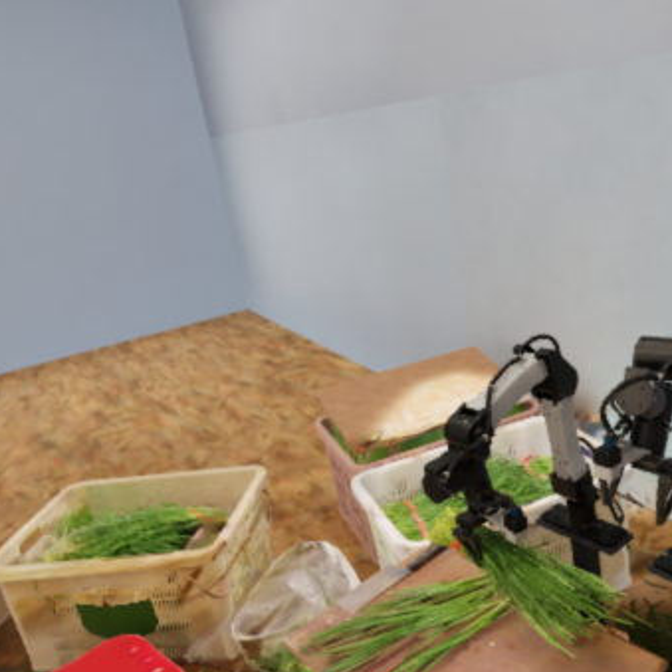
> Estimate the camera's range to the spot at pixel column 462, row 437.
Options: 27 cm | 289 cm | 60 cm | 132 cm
132 cm
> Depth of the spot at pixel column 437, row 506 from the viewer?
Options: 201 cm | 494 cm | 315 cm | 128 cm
201 cm
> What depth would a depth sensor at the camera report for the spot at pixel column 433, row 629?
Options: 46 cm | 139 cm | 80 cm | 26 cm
139 cm
